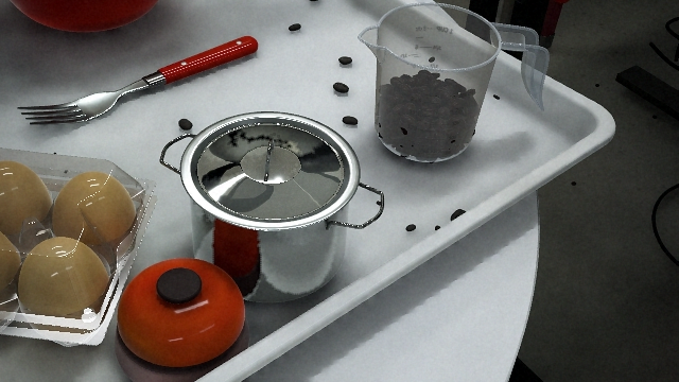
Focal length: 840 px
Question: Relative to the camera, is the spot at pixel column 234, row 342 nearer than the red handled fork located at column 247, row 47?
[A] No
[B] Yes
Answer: B

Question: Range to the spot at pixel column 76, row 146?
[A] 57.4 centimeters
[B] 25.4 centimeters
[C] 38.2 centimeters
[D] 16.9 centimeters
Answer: A

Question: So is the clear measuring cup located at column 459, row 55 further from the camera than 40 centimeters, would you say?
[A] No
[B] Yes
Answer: B

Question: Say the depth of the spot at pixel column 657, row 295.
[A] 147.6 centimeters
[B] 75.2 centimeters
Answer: A

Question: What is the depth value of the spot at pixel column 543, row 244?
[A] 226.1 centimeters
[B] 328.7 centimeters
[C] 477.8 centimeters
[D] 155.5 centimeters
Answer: D

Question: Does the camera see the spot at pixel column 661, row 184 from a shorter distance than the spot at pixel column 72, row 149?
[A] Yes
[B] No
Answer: B

